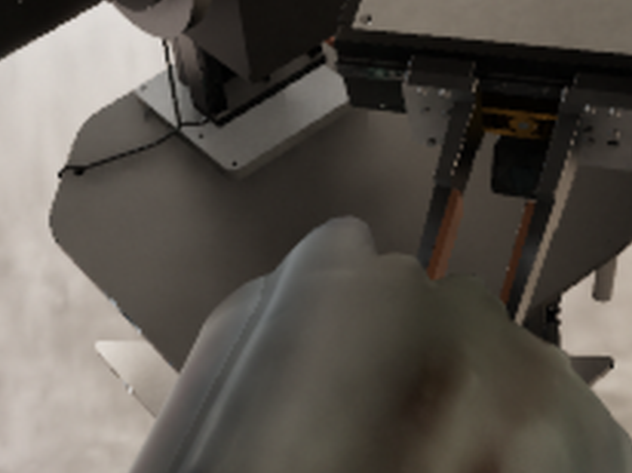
Is the spot at column 250, row 351 nearer to the point the photo was taken from than the spot at column 329, row 161? Yes or no? -> yes
The spot at column 504, row 234: more than 2.4 metres from the lens or not? Yes or no? -> no
Compute the depth of the spot at column 326, row 342 in camera coordinates. Use a full sentence. -> The z-distance from the camera to the spot at column 326, row 342 is 0.323 metres.
Can you tell how far the spot at column 520, row 360 is from the camera? Use a full sentence. -> The spot at column 520, row 360 lies at roughly 0.327 metres from the camera.
What is the direct line distance between the spot at column 250, row 351 and the spot at column 326, row 342? Use a full sentence. -> A string stretched from the spot at column 250, row 351 to the spot at column 326, row 342 would measure 0.024 metres.
I need to know: is the spot at column 483, row 363 over 0.7 metres from the camera? Yes or no? -> no
